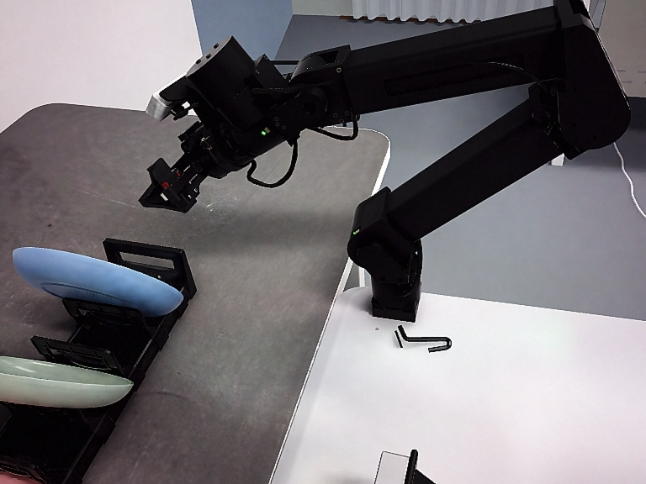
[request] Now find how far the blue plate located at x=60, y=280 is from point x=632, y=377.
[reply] About 24.7in
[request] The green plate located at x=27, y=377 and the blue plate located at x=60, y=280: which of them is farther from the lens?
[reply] The blue plate
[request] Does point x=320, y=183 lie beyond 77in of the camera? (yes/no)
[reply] No
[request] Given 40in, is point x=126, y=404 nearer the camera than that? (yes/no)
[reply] Yes
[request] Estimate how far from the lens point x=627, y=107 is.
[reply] About 19.6in
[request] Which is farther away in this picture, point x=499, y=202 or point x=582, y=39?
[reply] Point x=499, y=202
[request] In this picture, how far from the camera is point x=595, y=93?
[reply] About 19.5in
